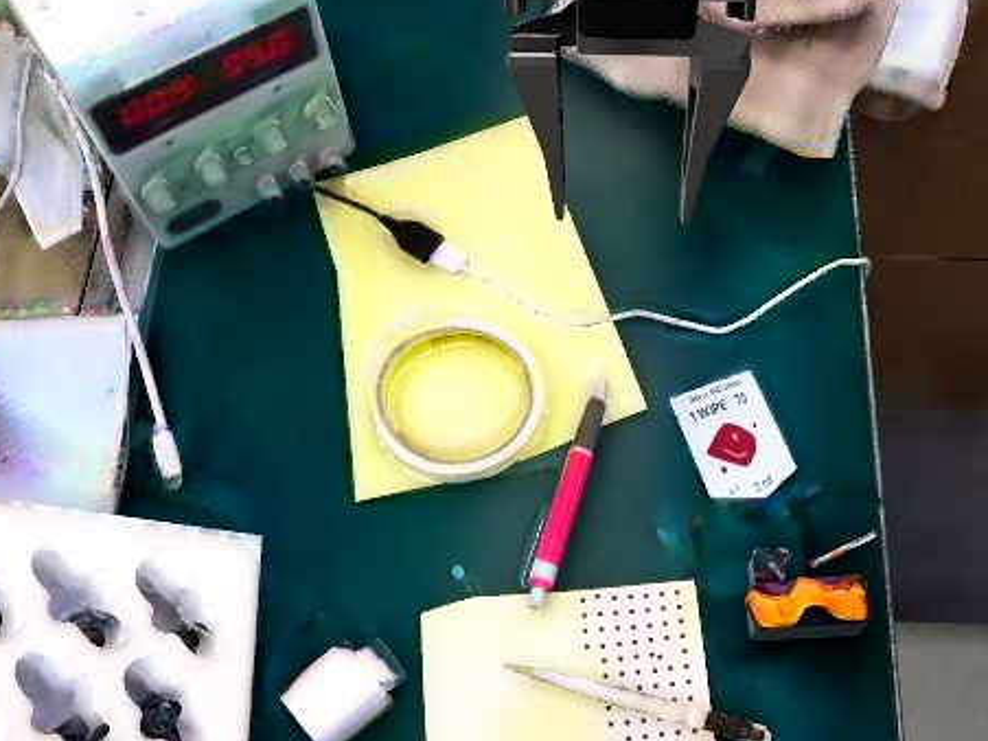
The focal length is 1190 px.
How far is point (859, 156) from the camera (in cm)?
94.7
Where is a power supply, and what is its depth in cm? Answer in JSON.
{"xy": [233, 123], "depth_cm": 65.0}
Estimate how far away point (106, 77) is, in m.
0.57
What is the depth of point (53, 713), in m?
0.55
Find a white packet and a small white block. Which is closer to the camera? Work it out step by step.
White packet: pixel (756, 463), depth ≈ 65.9 cm
Small white block: pixel (336, 698), depth ≈ 57.8 cm
Compare the depths: 57.8 < 65.9
Closer to the camera: small white block
